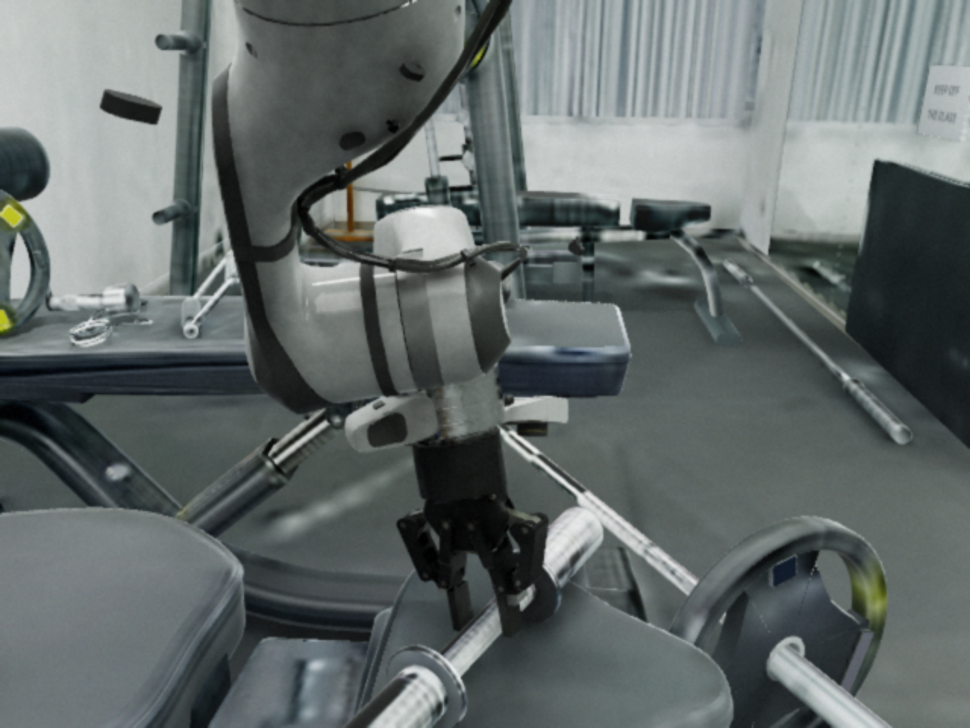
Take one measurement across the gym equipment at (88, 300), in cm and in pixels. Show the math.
Real span ~ 16.0 cm
Endpoints: (45, 302), (142, 298)
Span in the image = sqrt((142 - 45)**2 + (302 - 298)**2) = 97 px
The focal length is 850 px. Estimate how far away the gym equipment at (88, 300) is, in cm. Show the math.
Distance = focal length * real span / span in the image = 850 * 16.0 / 97 = 140.2 cm
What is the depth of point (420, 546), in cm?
74.0
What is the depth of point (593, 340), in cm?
130.3
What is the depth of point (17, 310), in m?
1.392
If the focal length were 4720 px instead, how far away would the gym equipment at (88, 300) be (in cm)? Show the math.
Distance = focal length * real span / span in the image = 4720 * 16.0 / 97 = 778.6 cm
